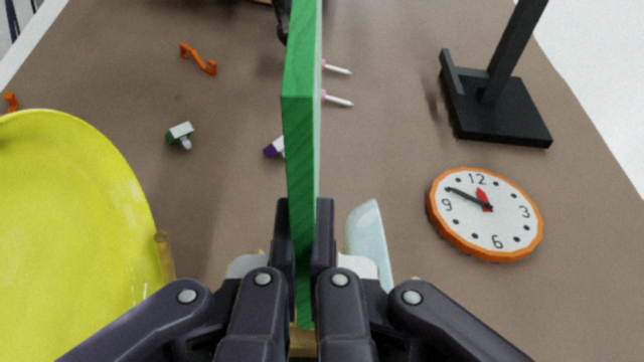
Q: The hook near (200, 63) vs the clock near (484, 230): is the first one nearer the camera? Return JSON.
A: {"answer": false}
Q: 40 centimeters: is the sign post near (508, 116) farther than that from the camera? Return JSON.
A: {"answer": true}
Q: ok so the spot at pixel (124, 179) and the spot at pixel (613, 141), which one is further away from the camera in this shot
Return JSON.
A: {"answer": "spot at pixel (613, 141)"}
Q: Report the depth value at the spot at pixel (89, 304). Answer in cm. Return JSON.
A: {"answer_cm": 25.9}
Q: How far does the camera sit from the spot at pixel (116, 145), in cm? Return JSON.
A: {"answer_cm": 52.0}
Q: Depth of the spot at pixel (305, 149) from the viewer, in cm? Return JSON.
A: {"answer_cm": 10.9}
Q: What depth does the camera see the spot at pixel (572, 235) at, in cm? Return JSON.
A: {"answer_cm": 53.0}
Q: Camera-to-spot at pixel (618, 152) range, in cm? Return JSON.
A: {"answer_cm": 65.6}
